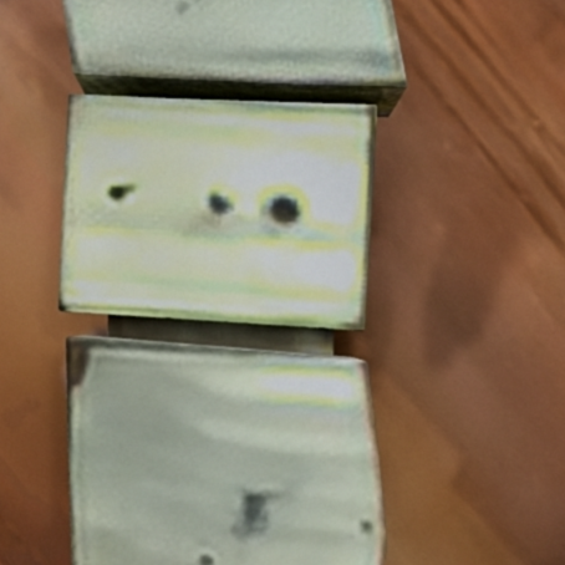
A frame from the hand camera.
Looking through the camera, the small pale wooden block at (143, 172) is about four inches away.
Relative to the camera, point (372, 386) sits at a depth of six inches.
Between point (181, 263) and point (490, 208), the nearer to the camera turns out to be point (181, 263).
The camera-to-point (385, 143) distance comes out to seven inches.
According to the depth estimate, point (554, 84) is seven inches from the camera.
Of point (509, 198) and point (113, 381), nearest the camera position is point (113, 381).
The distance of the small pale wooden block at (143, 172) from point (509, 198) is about four inches.
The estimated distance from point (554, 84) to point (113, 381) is six inches.
